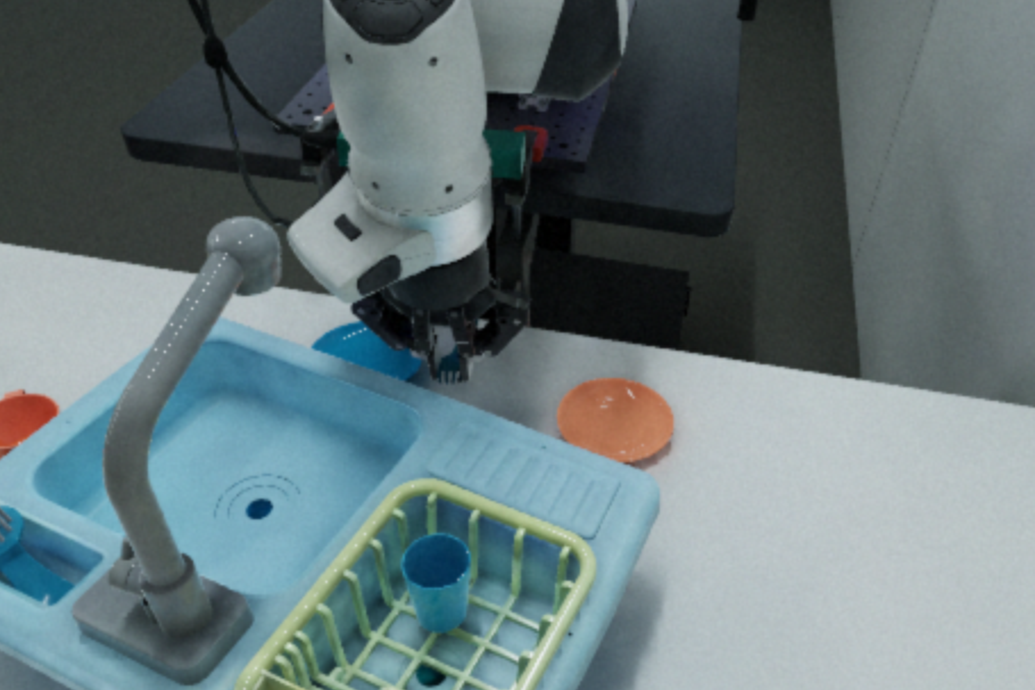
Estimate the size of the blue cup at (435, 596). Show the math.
Real size ≈ 6.1 cm
Edges: (435, 532), (435, 632)
Size in pixels = 632 − 532 = 100 px
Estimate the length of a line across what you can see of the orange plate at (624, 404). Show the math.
Real size ≈ 9.8 cm
Edges: (557, 420), (672, 420)
Size in pixels = 672 − 557 = 115 px
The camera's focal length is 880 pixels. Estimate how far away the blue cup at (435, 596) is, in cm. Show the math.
Depth = focal length × real size / size in pixels = 880 × 6.1 / 100 = 53.7 cm
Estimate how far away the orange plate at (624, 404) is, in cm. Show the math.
Depth = focal length × real size / size in pixels = 880 × 9.8 / 115 = 75.0 cm
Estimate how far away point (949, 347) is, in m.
1.26
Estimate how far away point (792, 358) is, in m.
1.86
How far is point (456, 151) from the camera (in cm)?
50.4
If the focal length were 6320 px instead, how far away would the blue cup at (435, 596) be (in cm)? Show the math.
Depth = focal length × real size / size in pixels = 6320 × 6.1 / 100 = 385.5 cm
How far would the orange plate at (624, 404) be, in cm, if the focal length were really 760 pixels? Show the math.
Depth = focal length × real size / size in pixels = 760 × 9.8 / 115 = 64.8 cm
